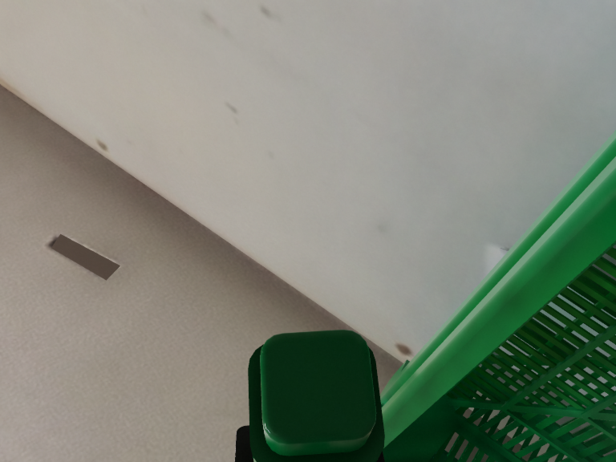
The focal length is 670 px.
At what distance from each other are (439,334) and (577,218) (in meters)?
0.131

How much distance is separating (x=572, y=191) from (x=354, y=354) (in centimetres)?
11.1

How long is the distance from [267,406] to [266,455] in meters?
0.013

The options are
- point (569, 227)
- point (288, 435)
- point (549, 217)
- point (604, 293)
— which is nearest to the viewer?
point (288, 435)

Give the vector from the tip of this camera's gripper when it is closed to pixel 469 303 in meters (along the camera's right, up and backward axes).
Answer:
(0.061, 0.032, -0.072)

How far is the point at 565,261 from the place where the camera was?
167mm

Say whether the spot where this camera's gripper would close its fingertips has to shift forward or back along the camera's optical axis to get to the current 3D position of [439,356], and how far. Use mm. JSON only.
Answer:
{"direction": "forward", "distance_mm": 53}

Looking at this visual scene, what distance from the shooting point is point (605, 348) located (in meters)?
0.261

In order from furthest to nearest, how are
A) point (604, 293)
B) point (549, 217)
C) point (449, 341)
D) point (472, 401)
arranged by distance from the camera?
point (472, 401) > point (604, 293) > point (449, 341) > point (549, 217)

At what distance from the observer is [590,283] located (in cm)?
28.3

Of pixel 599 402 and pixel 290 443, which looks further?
pixel 599 402

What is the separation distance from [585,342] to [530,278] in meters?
0.154

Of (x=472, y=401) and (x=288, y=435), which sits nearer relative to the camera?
(x=288, y=435)

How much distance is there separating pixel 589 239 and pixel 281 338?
0.087 meters

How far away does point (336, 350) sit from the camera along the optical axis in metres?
0.110

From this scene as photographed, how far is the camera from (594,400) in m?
0.336

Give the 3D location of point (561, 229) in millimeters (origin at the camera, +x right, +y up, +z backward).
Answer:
(62, 0, -164)

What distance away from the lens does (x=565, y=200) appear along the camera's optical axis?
19.4 centimetres

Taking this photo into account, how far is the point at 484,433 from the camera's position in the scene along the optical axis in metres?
0.356

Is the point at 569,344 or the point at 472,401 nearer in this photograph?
the point at 569,344

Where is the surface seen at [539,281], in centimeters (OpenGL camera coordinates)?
(6.1, -1.3, -17.7)

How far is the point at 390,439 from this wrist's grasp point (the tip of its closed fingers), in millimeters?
125

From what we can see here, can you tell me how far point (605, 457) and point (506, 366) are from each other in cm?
6.3

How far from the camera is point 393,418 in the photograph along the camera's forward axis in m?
0.279

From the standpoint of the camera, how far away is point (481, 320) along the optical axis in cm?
20.3

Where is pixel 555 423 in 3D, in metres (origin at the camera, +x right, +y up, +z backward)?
(0.135, -0.105, -0.366)

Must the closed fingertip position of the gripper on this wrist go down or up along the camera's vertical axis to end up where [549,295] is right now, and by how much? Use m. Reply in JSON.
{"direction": "up", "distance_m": 0.042}
